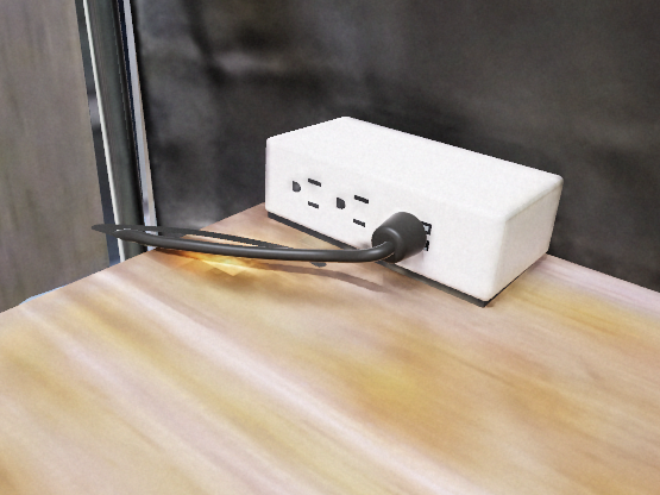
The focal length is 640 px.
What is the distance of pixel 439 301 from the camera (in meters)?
0.296

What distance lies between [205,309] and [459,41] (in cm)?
18.9

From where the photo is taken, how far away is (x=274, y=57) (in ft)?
1.369

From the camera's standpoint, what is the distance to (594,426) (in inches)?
9.01

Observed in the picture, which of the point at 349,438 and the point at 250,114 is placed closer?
the point at 349,438

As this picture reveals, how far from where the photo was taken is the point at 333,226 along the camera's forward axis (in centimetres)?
33.3

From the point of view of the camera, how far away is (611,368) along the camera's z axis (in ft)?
0.847

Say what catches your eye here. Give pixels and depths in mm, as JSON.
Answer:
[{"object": "white power socket box", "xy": [506, 218], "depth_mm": 272}]

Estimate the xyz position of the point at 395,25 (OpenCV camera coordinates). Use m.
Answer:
(0.036, -0.122, 0.350)

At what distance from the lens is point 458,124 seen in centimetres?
36.0

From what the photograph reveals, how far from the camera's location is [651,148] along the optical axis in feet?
0.964

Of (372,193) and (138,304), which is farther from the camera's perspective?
(372,193)

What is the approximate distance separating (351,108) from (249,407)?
230 millimetres

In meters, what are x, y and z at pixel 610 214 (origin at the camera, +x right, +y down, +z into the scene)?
(0.141, -0.016, 0.320)

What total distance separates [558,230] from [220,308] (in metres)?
0.186

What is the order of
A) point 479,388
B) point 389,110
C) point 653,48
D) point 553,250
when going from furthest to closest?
point 389,110
point 553,250
point 653,48
point 479,388

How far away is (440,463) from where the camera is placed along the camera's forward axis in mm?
211
